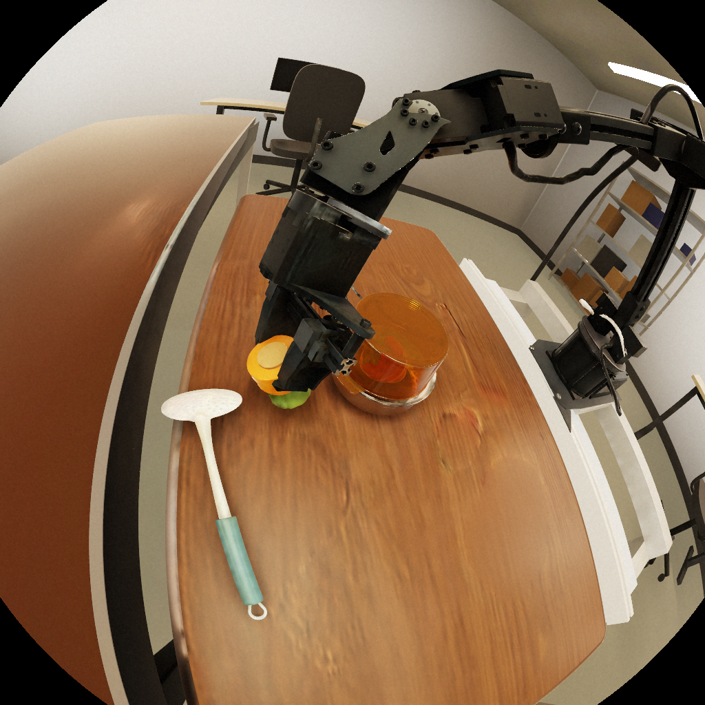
Who's farther from the camera here, pixel [252, 606] or pixel [509, 120]?
Answer: Farther: pixel [252, 606]
Pixel [506, 135] and the white ladle located at [230, 538]: which of them is farther from the lens?
Answer: That's the white ladle located at [230, 538].
Measure how much further back pixel [404, 401] is relative to pixel [369, 226].
Answer: Looks like 12.7 cm.
Distance of pixel [509, 120] relative to pixel [210, 414]?
Answer: 22.9 cm or so.
How far away does pixel [210, 414] sit from the point where this was shot?
Answer: Close to 16.5 cm.
